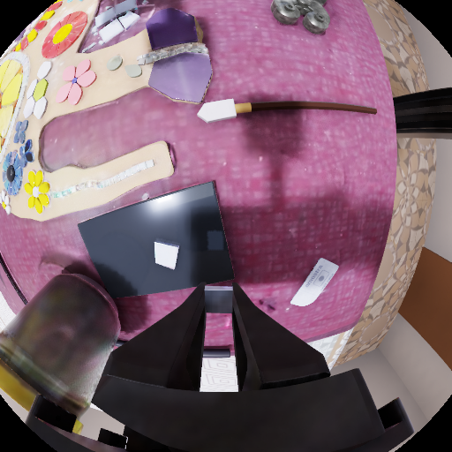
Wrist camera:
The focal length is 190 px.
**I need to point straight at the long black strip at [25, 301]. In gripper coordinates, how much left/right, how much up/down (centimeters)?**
28.7 centimeters left / 8.2 centimeters down

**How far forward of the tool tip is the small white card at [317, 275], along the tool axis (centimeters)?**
4.4 centimeters

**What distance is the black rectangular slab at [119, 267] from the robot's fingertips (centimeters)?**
9.2 centimeters

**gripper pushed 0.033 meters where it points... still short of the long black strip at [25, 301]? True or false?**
false

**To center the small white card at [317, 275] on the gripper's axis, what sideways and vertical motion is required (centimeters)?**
9.2 centimeters right / 2.8 centimeters down

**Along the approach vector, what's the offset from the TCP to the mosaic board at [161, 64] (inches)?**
1.9 inches

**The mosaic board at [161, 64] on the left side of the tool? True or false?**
true

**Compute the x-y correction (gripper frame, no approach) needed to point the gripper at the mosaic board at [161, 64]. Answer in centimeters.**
4.1 centimeters left / 14.8 centimeters up

